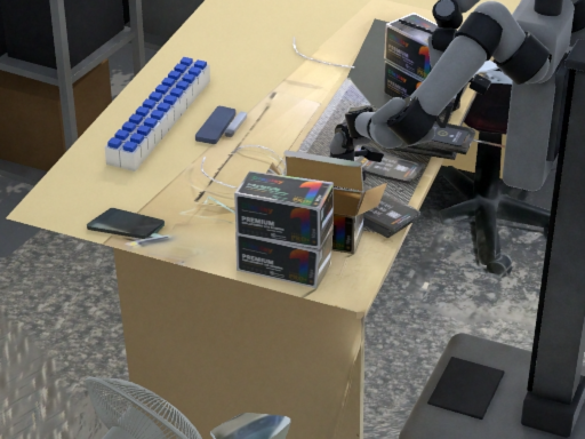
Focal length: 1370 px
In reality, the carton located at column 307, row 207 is 0.14 m wide.
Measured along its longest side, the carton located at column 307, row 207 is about 0.22 m.
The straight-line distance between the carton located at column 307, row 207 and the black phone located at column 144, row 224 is 0.47 m.
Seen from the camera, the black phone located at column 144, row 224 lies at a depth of 3.13 m.
